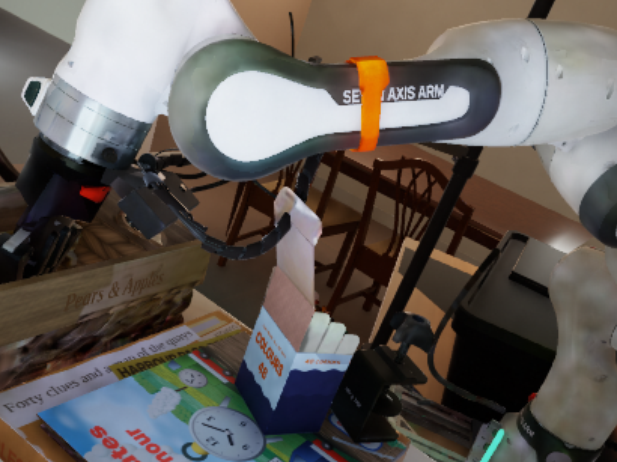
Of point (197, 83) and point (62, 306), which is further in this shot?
point (62, 306)

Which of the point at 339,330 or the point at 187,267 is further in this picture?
the point at 187,267

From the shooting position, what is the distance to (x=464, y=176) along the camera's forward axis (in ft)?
3.985

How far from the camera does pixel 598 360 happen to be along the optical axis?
3.151 feet

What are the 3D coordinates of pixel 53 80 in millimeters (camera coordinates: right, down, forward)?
(-204, -120, 547)

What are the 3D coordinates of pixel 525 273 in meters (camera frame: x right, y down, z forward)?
(0.438, 0.088, 1.411)

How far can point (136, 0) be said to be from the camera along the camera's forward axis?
51.8 centimetres

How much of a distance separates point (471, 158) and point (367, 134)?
731 mm

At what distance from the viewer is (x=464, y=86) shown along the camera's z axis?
53.7 cm

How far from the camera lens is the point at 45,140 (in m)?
0.558

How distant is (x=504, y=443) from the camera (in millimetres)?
1023

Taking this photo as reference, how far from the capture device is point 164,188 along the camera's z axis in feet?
1.700

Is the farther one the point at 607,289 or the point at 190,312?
the point at 607,289

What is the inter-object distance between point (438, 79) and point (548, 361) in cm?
74.5

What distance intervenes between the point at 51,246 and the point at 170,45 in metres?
0.198

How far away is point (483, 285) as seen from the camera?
52.09 inches

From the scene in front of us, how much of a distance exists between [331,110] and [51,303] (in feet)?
0.892

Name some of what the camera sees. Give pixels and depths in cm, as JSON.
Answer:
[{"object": "black clamp", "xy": [386, 364], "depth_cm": 59.4}]
